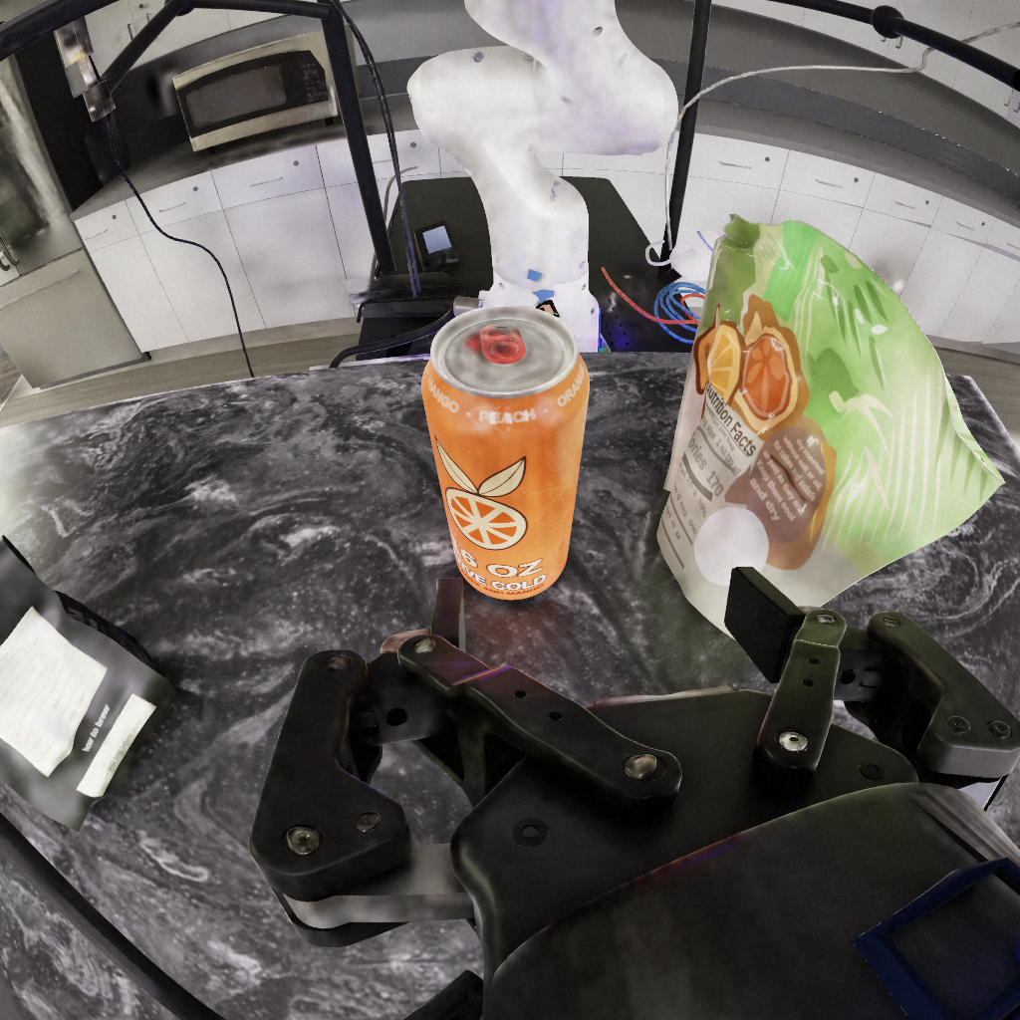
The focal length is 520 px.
How wide do my fingers need to spread to hold the orange can located at (508, 541) in cm? Return JSON.
Answer:
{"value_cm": 6.2}
